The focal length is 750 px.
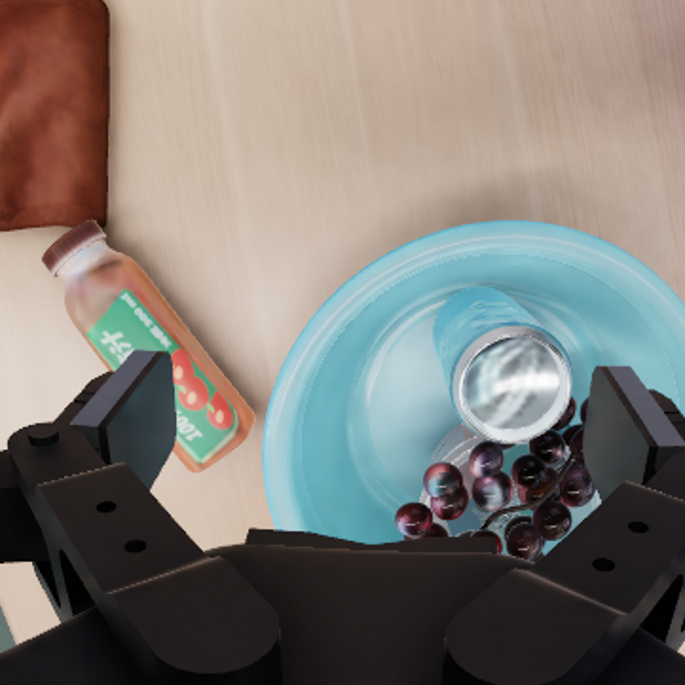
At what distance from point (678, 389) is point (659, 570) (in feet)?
1.02

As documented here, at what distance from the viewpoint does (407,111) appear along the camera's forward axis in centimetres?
39.3

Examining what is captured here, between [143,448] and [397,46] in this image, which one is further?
[397,46]

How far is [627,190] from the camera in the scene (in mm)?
395

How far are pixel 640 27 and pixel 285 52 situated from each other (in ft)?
0.66

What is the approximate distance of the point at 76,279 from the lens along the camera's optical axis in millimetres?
380

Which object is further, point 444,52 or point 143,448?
point 444,52

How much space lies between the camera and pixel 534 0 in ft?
1.23

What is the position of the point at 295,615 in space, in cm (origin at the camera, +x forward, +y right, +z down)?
(7.7, -0.5, 2.9)

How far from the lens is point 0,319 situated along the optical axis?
43.1cm

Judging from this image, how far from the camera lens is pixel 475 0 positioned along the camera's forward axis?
0.38 metres

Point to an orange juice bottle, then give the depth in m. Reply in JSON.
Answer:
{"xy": [105, 314], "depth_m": 0.380}

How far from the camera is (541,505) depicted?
33.8 cm

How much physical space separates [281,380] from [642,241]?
0.717 ft

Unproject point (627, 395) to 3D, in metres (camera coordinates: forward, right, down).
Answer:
(0.129, 0.051, 0.010)

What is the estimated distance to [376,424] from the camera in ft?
1.40

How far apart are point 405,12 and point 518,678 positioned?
38.5 centimetres

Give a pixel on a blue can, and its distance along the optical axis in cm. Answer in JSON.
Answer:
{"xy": [522, 372], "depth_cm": 30.7}

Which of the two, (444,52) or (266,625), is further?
(444,52)

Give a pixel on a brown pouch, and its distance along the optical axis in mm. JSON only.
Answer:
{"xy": [23, 103], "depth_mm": 390}
